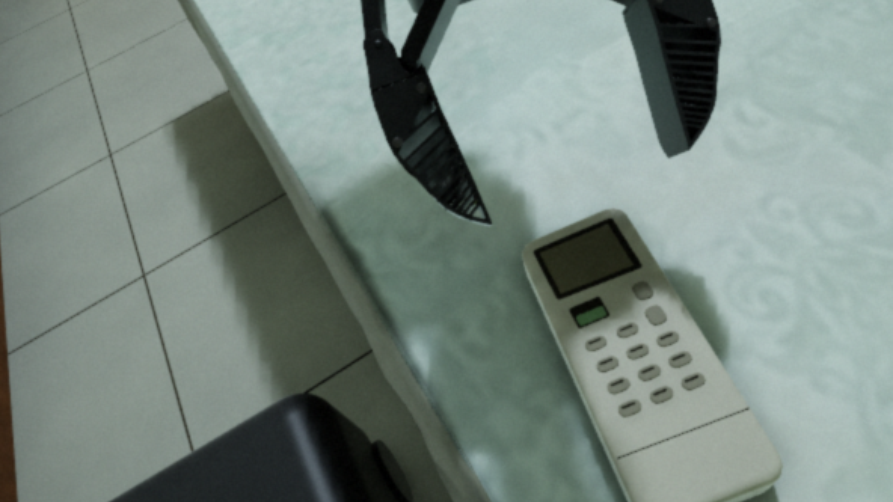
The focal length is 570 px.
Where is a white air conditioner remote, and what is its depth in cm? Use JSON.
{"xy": [602, 284], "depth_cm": 25.8}
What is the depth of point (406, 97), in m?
0.209
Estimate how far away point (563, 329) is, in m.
0.250
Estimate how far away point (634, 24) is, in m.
0.227
